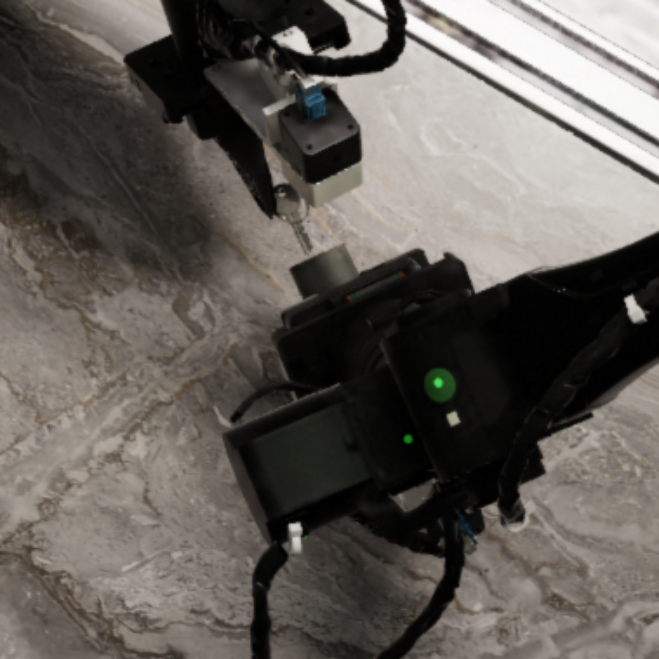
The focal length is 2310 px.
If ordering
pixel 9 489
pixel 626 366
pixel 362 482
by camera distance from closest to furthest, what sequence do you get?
pixel 626 366 < pixel 362 482 < pixel 9 489

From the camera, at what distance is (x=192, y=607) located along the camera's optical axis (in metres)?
1.268

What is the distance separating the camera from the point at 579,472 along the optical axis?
4.236 feet

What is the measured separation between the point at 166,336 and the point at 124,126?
0.121 metres

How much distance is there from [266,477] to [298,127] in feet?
0.577

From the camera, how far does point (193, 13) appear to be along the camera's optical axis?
3.691ft

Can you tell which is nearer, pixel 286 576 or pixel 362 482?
pixel 362 482

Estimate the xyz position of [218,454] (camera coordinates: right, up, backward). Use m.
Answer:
(-0.061, -0.069, -1.279)

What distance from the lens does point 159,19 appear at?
51.47 inches

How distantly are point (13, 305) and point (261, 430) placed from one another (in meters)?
0.291

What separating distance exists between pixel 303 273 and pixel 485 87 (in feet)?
0.573

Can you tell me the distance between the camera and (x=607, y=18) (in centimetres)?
132.0

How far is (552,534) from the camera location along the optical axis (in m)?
1.286

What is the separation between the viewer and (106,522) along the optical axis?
4.168 feet

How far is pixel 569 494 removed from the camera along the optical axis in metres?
1.289

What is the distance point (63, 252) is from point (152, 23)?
140 mm

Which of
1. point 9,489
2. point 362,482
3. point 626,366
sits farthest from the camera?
point 9,489

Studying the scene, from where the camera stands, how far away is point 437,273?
1134mm

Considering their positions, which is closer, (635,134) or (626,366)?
(626,366)

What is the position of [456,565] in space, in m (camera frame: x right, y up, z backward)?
(0.063, -0.117, -1.144)

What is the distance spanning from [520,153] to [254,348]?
0.188 metres

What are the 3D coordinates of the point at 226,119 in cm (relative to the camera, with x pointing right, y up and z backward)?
(-5.1, 10.4, -114.4)
